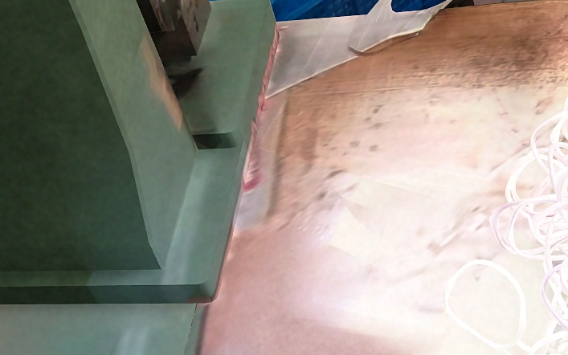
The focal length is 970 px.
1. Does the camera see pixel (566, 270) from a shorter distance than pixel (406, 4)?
Yes
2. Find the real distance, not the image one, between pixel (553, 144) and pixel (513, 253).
Roughly 9.2 cm
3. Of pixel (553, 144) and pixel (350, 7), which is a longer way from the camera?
Pixel (350, 7)
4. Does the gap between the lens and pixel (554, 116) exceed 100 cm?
No
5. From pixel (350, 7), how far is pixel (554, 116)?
Roughly 62.8 cm
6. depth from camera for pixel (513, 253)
Roughly 76.8 cm
